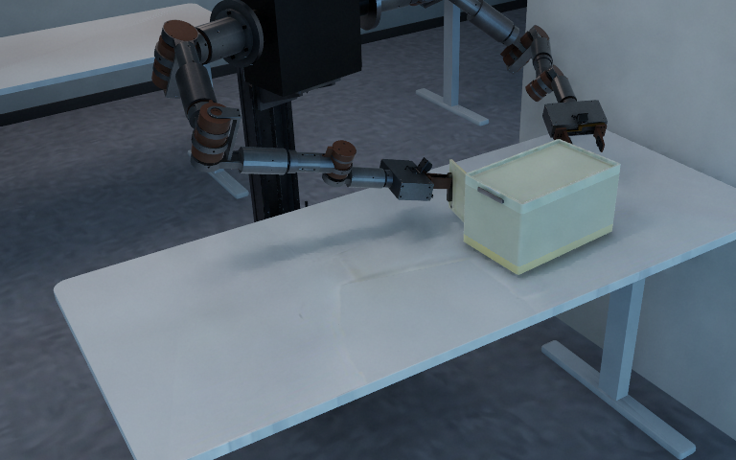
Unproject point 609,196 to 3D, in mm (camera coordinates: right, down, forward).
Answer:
(565, -77, 1989)

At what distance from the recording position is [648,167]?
7.767ft

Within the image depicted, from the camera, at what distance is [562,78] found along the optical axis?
7.489ft

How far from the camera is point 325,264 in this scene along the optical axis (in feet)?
6.515

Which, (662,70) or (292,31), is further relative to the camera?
(662,70)

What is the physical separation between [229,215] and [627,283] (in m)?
2.339

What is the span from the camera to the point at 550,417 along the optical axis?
267.2cm

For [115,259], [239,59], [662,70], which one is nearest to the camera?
[239,59]

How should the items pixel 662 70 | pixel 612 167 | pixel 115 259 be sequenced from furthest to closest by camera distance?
1. pixel 115 259
2. pixel 662 70
3. pixel 612 167

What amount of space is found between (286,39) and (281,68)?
0.076 m

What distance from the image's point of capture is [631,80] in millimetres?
2490

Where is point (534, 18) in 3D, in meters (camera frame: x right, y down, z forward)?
(0.539, -0.685, 2.763)

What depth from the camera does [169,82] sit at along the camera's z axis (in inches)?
79.88

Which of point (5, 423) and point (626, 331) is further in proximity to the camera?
point (5, 423)

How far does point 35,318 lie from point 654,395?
2245 millimetres

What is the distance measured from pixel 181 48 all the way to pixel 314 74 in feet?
1.581

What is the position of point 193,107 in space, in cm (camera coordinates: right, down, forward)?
(-37.2, -26.0, 181.3)

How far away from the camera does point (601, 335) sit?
294.2cm

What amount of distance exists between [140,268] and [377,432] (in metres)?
1.009

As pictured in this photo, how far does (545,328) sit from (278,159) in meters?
1.557

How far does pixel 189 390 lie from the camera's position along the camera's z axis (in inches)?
63.45

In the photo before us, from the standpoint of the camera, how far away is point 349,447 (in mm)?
2590

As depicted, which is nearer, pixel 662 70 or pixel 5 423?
pixel 662 70
